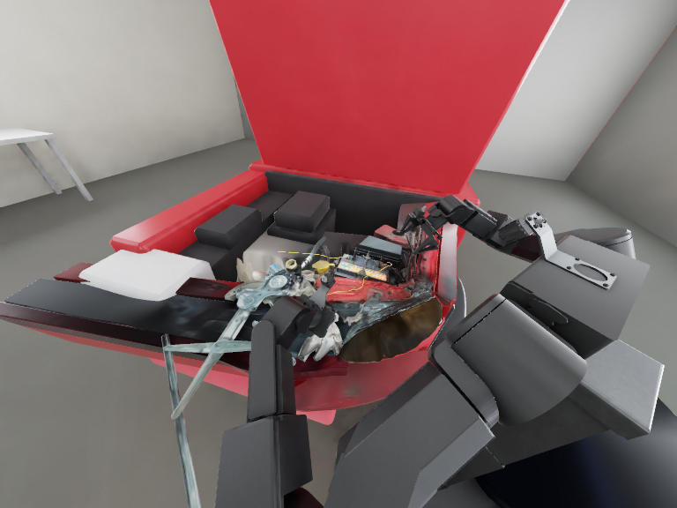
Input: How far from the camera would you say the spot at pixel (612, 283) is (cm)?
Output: 31.2cm
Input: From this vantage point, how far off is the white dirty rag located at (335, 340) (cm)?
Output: 63.0cm
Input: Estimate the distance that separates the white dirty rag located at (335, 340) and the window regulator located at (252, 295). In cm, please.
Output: 32.4cm
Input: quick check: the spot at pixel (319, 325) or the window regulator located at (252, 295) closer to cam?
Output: The spot at pixel (319, 325)
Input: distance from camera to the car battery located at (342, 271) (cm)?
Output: 94.8cm
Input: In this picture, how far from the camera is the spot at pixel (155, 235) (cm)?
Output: 93.6cm
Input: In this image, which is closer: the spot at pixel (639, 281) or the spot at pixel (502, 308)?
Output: The spot at pixel (502, 308)
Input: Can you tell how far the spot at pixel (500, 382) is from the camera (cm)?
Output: 23.3cm
